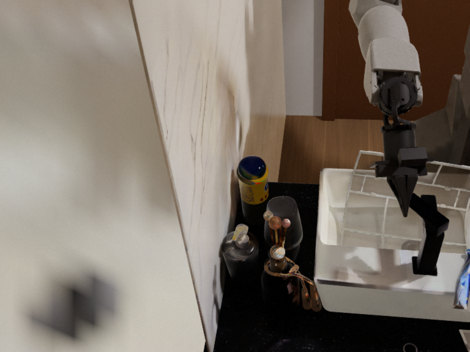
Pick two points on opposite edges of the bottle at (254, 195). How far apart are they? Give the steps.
Actual size ≈ 6.4 cm
Endpoints: (241, 196), (268, 194)
Size in pixels = √((268 − 241)² + (196 − 194)²) = 27 px
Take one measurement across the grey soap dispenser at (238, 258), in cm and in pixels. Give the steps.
Actual size ≈ 7.3 cm
Endpoints: (224, 258), (258, 258)
Size in pixels = 258 − 224 = 34 px
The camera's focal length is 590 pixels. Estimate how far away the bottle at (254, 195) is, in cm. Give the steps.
Depth = focal length × actual size / size in pixels = 590 × 6.4 / 27 = 139.9 cm
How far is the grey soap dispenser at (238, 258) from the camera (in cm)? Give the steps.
Depth = focal length × actual size / size in pixels = 590 × 7.3 / 34 = 126.7 cm
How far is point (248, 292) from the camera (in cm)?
131.7
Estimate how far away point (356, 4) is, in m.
1.366
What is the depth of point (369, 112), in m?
2.770
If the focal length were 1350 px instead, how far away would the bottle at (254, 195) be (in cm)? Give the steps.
Depth = focal length × actual size / size in pixels = 1350 × 6.4 / 27 = 320.0 cm
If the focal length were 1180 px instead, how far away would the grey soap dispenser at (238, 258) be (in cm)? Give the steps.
Depth = focal length × actual size / size in pixels = 1180 × 7.3 / 34 = 253.4 cm
